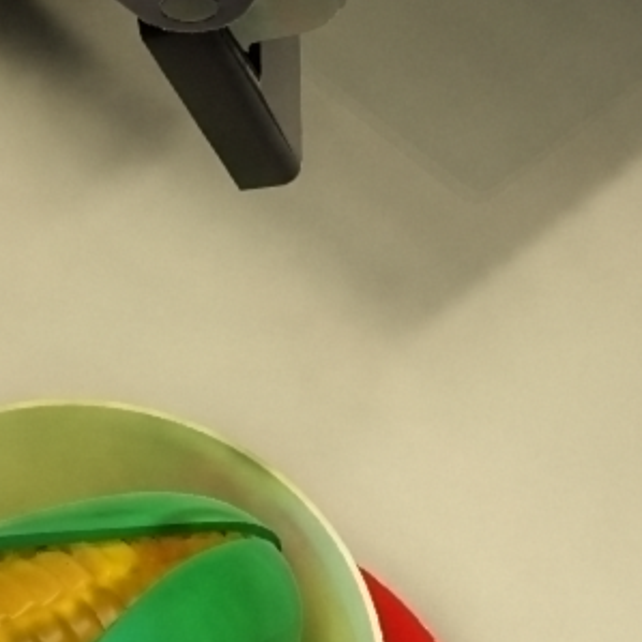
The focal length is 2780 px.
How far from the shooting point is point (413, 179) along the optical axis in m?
0.491

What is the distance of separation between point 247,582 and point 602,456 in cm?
10.6

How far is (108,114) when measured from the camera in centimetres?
48.9

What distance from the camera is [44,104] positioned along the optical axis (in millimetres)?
488

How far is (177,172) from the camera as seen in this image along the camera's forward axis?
0.483 m

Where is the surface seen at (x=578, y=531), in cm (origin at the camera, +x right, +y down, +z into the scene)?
(4.1, 3.4, 44.7)

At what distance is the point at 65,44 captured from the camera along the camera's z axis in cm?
49.8

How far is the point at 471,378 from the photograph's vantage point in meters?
0.464

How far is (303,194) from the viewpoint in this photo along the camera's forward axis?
484 mm

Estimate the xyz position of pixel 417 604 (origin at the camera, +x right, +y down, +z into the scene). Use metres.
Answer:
(0.015, 0.044, 0.433)

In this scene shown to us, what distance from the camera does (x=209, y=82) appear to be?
10.48 inches

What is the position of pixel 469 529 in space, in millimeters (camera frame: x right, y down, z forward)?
(24, 33, 444)

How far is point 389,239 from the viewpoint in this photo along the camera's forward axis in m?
0.481
